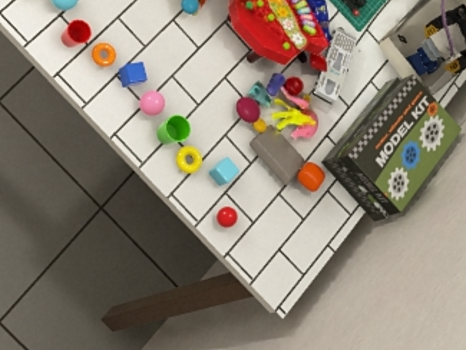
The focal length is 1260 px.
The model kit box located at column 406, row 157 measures 15 centimetres across.
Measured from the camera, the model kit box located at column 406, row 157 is 232 centimetres away.
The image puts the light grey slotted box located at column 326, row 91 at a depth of 234 centimetres.
